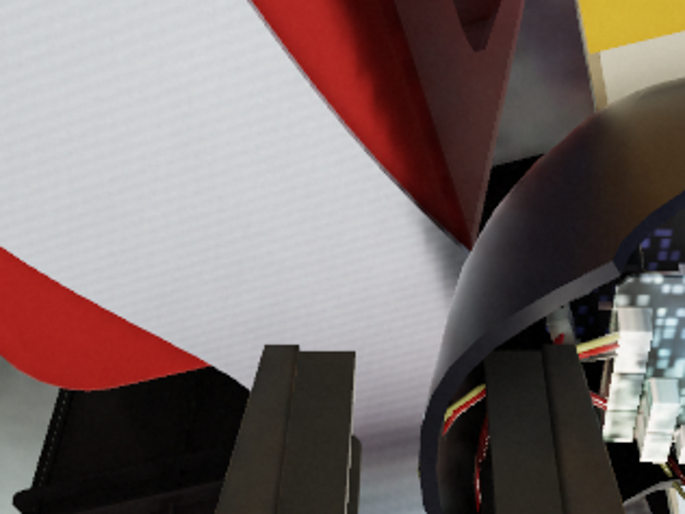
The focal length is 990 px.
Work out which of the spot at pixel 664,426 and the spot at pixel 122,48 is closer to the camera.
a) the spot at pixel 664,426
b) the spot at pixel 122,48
a
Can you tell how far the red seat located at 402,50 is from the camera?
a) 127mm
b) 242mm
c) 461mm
c
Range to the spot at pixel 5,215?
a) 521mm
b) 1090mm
a
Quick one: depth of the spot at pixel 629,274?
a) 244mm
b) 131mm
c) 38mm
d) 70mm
b
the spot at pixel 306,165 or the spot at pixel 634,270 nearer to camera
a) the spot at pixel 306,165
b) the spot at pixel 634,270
b
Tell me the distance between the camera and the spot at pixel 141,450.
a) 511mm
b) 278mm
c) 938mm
c
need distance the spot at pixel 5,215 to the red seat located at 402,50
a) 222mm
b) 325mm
a
